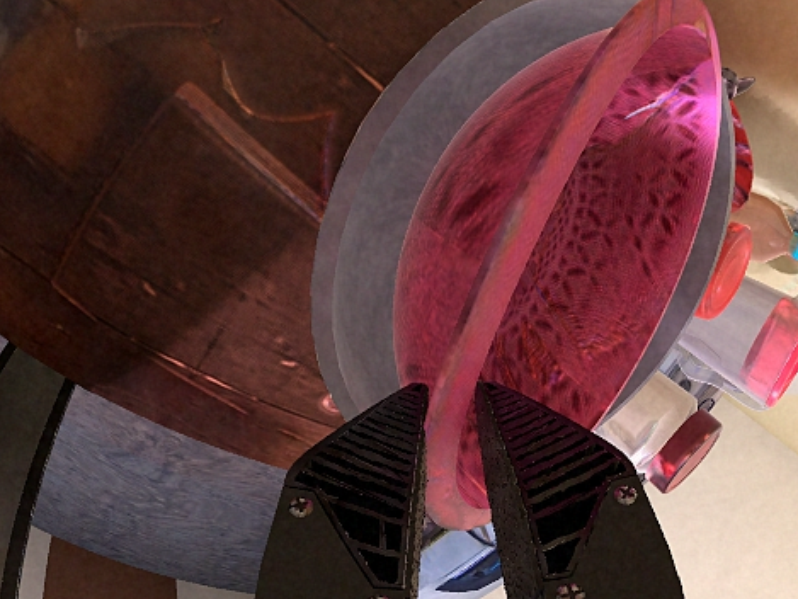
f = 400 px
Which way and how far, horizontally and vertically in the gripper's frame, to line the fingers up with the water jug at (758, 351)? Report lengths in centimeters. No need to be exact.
Right: 33 centimeters, then down: 12 centimeters.
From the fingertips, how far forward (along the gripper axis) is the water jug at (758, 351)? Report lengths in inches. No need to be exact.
6 inches.
